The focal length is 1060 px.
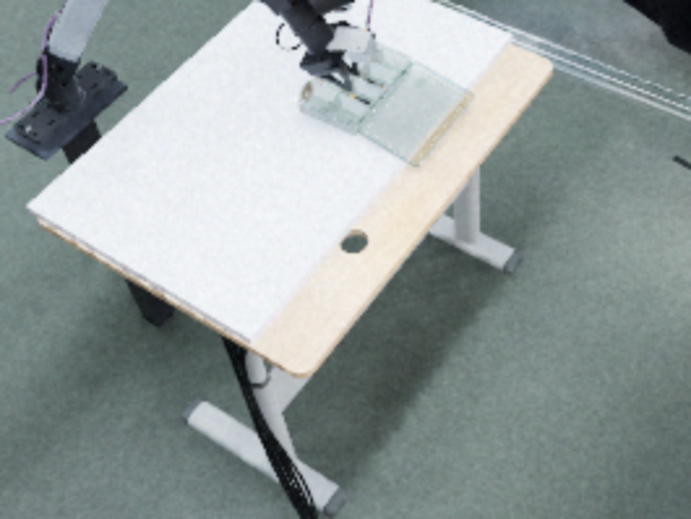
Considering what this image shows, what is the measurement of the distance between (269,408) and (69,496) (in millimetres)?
589

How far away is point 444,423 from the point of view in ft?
7.612

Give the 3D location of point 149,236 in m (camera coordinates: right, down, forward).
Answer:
(-0.324, -0.042, 1.820)

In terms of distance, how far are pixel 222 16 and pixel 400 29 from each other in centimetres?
124.8

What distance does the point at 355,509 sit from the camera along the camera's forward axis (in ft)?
7.327

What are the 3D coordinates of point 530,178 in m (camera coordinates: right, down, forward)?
(0.476, -0.208, 2.687)

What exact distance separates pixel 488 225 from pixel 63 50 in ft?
3.862

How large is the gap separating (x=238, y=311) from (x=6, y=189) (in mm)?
1376

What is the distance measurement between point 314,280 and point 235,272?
0.417ft

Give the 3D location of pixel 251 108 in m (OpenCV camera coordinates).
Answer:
(-0.171, -0.281, 1.969)

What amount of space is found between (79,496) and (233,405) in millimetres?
362

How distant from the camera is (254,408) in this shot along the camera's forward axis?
1.911m

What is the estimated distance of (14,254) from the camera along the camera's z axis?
2.729m

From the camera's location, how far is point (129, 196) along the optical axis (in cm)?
187.5

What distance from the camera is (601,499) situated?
218.0 centimetres

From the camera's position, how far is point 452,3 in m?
3.039

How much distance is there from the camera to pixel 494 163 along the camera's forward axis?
107.50 inches

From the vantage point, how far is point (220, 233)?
180.8 centimetres
